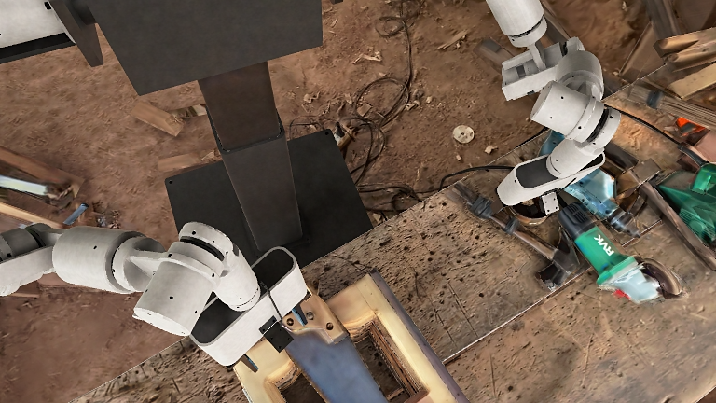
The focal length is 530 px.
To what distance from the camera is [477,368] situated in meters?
1.016

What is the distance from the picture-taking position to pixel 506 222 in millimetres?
1116

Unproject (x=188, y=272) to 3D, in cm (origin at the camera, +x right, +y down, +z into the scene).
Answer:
(-16.7, 7.1, 52.1)

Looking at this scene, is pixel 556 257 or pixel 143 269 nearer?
pixel 143 269

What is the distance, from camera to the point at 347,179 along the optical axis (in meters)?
1.713

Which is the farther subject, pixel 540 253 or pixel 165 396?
pixel 540 253

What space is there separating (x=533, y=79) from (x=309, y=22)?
1.352 feet

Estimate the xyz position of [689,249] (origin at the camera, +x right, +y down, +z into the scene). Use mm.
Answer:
(712, 103, 1131)

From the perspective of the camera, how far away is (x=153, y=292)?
50.9cm

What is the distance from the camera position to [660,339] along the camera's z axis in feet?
3.455

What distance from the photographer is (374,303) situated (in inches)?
37.10

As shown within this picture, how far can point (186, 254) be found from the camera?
0.529 metres

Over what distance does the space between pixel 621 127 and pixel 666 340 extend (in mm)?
509

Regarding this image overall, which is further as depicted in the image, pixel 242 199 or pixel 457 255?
pixel 242 199

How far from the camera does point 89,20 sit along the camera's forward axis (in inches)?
28.24

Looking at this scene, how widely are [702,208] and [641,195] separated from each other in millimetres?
118

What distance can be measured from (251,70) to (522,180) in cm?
48.7

